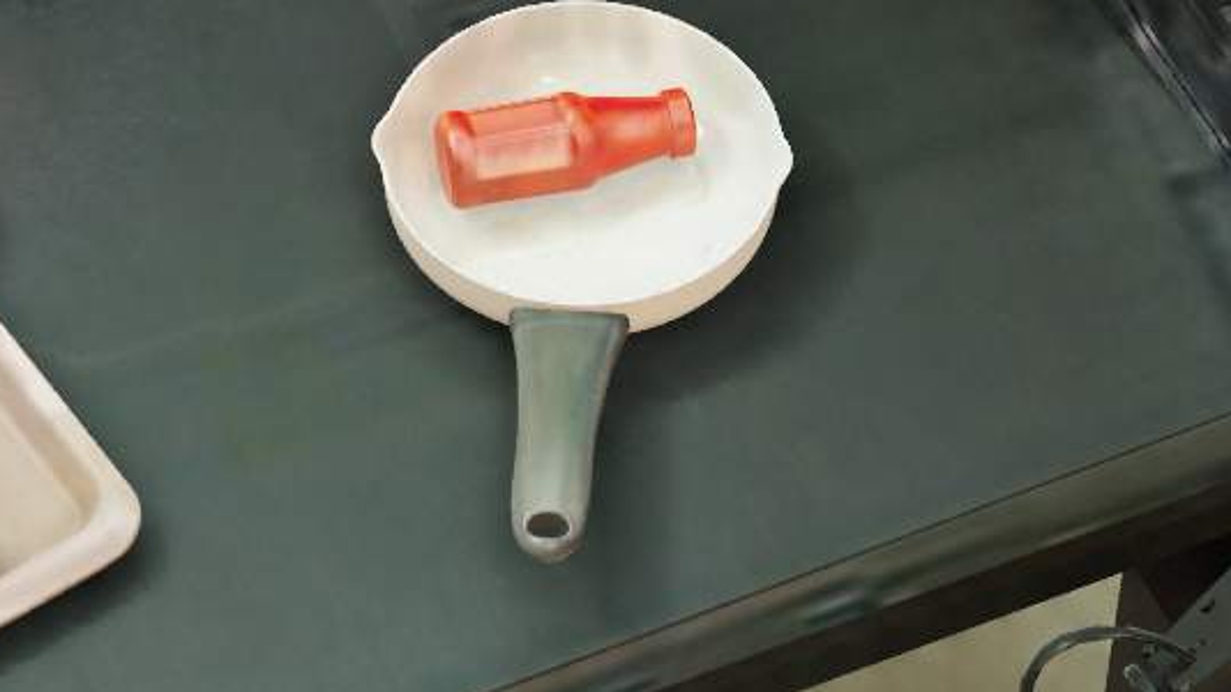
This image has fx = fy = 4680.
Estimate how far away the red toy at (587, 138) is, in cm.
138.1
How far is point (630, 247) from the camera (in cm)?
136.5
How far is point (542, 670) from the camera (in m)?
1.270
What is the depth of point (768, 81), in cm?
141.3
